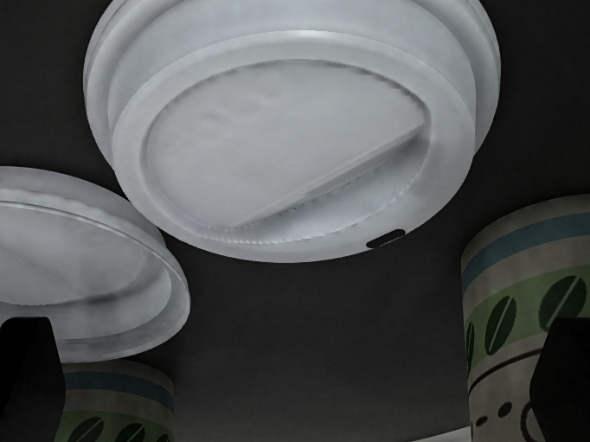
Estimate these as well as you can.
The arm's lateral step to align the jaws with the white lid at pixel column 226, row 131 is 0.5 inches left.
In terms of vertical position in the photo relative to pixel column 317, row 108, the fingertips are further down.
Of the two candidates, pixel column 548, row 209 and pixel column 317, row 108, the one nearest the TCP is pixel column 317, row 108.
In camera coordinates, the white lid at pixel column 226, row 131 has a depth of 5.1 inches.
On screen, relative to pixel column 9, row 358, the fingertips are higher.
